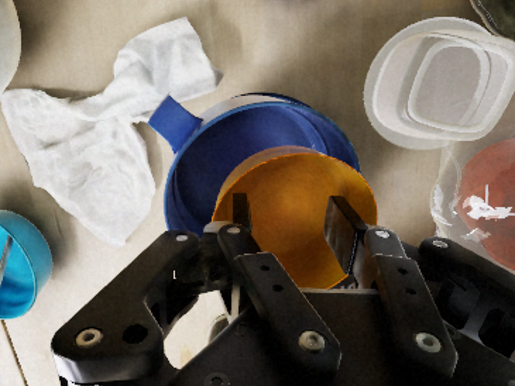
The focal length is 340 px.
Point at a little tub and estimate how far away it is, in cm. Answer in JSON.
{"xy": [425, 61], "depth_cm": 16.0}
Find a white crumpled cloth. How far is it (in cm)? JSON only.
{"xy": [72, 148], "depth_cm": 29.0}
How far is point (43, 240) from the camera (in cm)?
32.8
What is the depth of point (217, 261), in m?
0.117
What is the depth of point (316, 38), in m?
0.224
